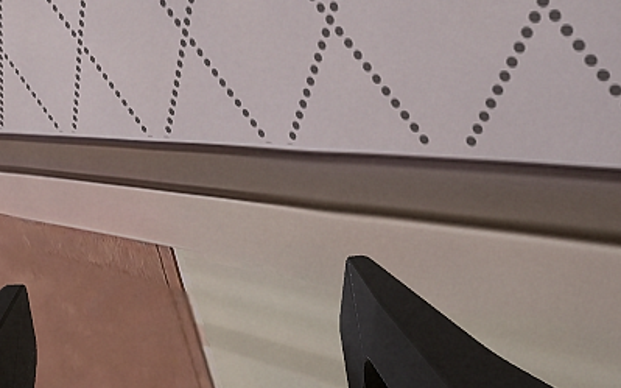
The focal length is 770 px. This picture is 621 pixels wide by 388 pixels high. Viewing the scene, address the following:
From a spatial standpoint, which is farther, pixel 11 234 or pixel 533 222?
pixel 11 234

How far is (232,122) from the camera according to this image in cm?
30.0

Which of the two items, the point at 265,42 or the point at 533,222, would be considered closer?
the point at 533,222

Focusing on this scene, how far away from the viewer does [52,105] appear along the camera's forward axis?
0.369 metres

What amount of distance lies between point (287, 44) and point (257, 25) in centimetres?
1.4

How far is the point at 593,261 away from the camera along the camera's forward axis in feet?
0.786

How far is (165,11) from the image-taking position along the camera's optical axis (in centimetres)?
29.4

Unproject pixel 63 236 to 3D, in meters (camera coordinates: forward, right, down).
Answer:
(0.420, -0.139, 0.024)

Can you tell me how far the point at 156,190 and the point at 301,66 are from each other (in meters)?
0.114

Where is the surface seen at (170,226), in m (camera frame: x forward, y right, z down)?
(0.354, -0.065, 0.015)

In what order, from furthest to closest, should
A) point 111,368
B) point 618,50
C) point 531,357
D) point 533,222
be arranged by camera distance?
1. point 111,368
2. point 531,357
3. point 533,222
4. point 618,50

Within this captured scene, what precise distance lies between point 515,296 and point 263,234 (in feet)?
0.340

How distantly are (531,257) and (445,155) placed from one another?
41mm

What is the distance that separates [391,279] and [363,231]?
185 mm

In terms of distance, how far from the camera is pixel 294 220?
0.304 metres

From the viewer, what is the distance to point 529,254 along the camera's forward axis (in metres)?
0.251

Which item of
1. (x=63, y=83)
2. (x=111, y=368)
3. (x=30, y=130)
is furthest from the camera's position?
(x=111, y=368)

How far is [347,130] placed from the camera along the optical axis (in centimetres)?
26.9

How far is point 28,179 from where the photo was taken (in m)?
0.416

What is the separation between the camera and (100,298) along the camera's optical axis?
0.425m

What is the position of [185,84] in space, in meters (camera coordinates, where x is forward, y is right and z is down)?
(0.306, -0.050, -0.044)

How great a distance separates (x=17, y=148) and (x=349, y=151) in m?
0.221
